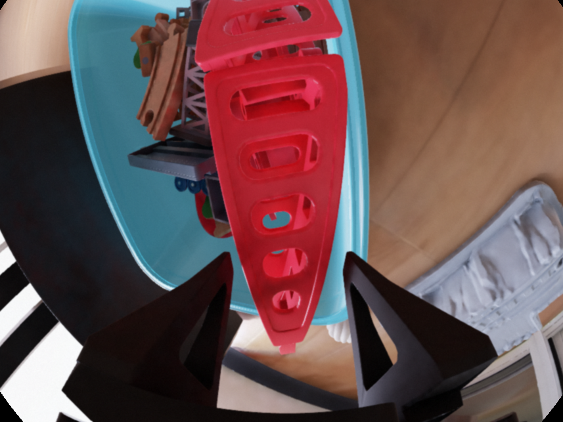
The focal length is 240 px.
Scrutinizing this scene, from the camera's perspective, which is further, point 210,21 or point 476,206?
point 476,206

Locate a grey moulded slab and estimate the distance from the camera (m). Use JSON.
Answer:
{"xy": [483, 269], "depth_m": 0.192}

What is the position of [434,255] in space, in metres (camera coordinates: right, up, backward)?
(0.194, -0.059, -0.251)

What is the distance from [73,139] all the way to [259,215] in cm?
26.7

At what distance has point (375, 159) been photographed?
0.223 metres

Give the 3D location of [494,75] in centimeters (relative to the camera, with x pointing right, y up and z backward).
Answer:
(20.8, 12.8, -13.3)

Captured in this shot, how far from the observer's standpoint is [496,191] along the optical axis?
0.185 meters

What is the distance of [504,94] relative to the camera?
13.6 cm

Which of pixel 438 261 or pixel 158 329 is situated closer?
pixel 158 329

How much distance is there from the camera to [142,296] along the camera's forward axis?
245 mm

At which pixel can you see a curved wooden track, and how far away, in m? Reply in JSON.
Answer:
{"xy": [159, 125], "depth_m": 0.159}

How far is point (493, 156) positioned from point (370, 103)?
0.148 m

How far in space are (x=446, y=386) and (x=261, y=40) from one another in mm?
109

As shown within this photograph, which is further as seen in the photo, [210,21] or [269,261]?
[269,261]

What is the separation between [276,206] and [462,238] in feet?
0.822

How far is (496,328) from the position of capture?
18.6 cm

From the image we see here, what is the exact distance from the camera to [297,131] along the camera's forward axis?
0.073m

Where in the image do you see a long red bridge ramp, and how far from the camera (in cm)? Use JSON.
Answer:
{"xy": [288, 295], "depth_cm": 12.4}

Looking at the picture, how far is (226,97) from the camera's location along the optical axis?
7.0 centimetres

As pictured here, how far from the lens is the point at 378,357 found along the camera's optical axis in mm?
78
